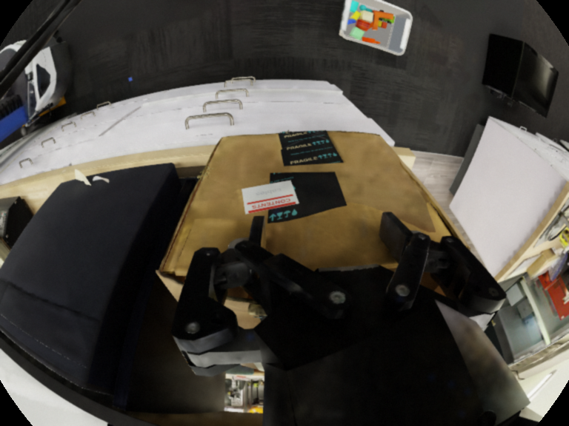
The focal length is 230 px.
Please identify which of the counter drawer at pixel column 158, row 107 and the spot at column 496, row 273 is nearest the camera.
the counter drawer at pixel column 158, row 107
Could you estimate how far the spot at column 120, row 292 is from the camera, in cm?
17.9 cm
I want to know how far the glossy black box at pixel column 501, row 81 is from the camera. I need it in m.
0.733 m
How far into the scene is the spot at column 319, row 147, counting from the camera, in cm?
27.4 cm
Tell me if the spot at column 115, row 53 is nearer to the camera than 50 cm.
no
